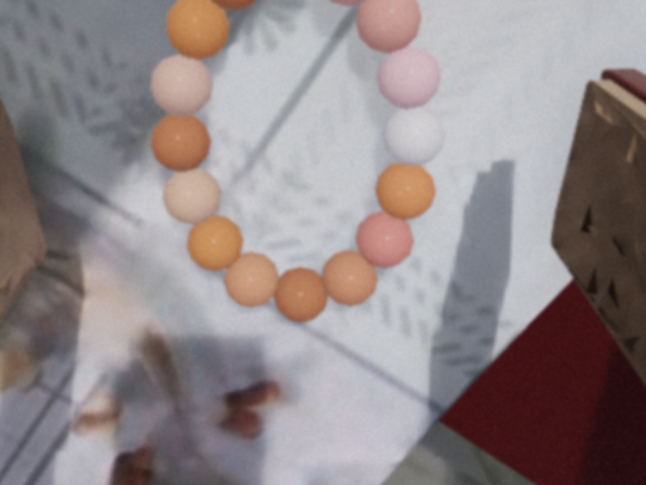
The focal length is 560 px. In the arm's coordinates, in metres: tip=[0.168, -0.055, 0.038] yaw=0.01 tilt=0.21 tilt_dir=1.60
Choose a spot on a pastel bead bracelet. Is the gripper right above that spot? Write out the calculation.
Pastel bead bracelet: at (416, 73)
Spot straight below the gripper: (294, 136)
Offset right in the image ~ 0.017 m
Offset up in the image ~ 0.011 m
Image right, in the arm's axes = (cos(yaw), sin(yaw)) = (cos(0.01), sin(0.01)) = (1.000, 0.010)
Image up, in the arm's axes = (-sin(yaw), cos(yaw)) = (-0.010, 1.000)
Move = offset right * image right + offset up * image up = 0.017 * (1.000, 0.010) + 0.011 * (-0.010, 1.000) = (0.017, 0.011) m
Target = tip + move = (0.168, -0.055) + (0.017, 0.011) = (0.185, -0.044) m
Distance to move = sqrt(0.017**2 + 0.011**2) = 0.02025 m
Lined up (within 0.02 m)? 0.02025 >= 0.02, so no
